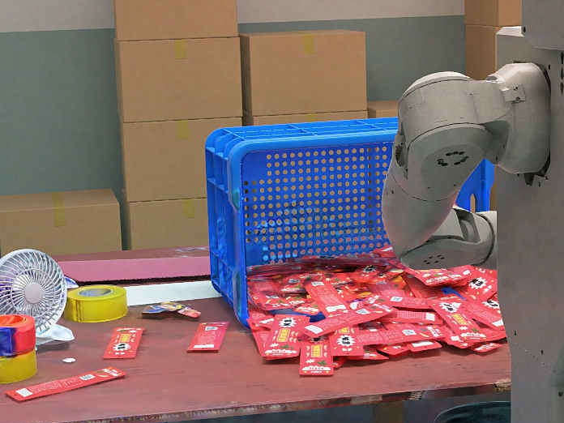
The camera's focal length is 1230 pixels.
What's the distance from my viewpoint to the red packet near (381, 288)?
A: 9.5 ft
B: 2.0 ft
C: 4.3 ft
-> A: 9.5 ft
Please tell me the depth of the white desk fan near (44, 289) as seen from the camera.
A: 8.6 ft
B: 4.7 ft
C: 2.5 ft
D: 15.9 ft
-> A: 8.6 ft
is the yellow tape roll near (91, 299) further away than 23 ft from cam
A: No
B: Yes
-> A: No
Is point (453, 137) less than 4 ft away from where the picture was taken?
A: Yes
B: No
-> B: No
